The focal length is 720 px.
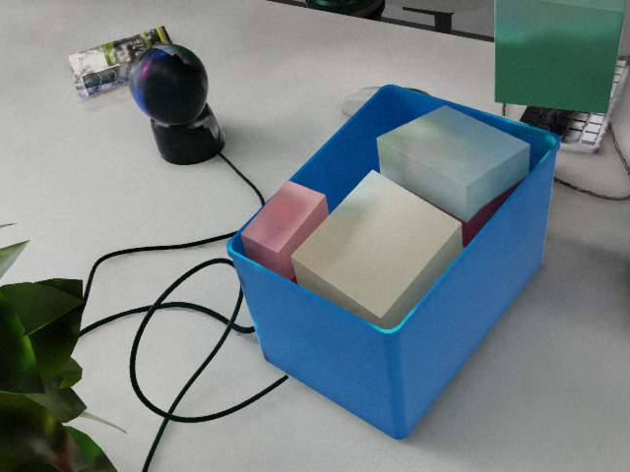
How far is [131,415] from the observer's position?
64.1 centimetres

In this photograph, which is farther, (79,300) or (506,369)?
(506,369)

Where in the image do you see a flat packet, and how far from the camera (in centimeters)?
[94,102], 105.3 centimeters

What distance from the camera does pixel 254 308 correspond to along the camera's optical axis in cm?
59.8

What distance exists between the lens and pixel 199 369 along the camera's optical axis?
2.124ft

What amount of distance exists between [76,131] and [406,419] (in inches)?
26.28

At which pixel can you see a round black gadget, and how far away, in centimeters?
(157, 86), 83.0 centimeters

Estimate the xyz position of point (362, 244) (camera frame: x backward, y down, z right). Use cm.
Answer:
(-52.7, 0.6, 3.5)

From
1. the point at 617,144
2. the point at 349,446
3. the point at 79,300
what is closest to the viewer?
the point at 79,300

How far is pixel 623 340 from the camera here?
623 mm

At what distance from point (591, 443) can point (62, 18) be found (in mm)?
1142

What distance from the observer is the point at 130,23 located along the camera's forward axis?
1.24m

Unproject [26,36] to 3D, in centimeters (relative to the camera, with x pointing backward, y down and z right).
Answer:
(-126.6, -35.2, -51.0)

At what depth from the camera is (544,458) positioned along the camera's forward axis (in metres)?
0.56

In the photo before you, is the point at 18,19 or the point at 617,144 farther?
the point at 18,19

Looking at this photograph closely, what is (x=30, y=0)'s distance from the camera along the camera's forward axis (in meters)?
1.39

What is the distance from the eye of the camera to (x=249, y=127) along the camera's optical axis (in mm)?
948

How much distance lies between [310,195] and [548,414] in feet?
0.85

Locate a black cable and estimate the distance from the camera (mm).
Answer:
(209, 240), 786 mm

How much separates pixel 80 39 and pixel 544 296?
911mm
